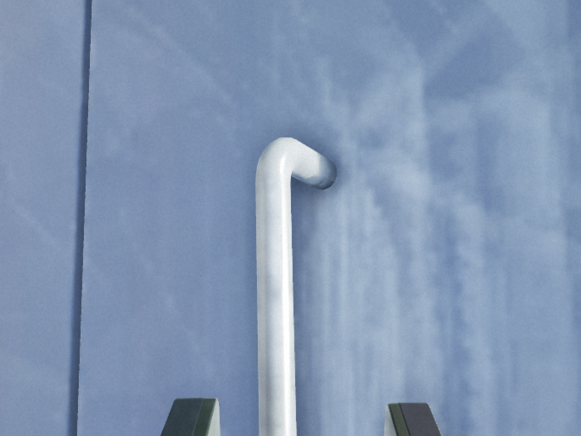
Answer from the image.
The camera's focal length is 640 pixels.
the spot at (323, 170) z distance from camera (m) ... 0.145
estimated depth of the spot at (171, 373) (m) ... 0.166
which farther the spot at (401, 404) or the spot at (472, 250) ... spot at (472, 250)
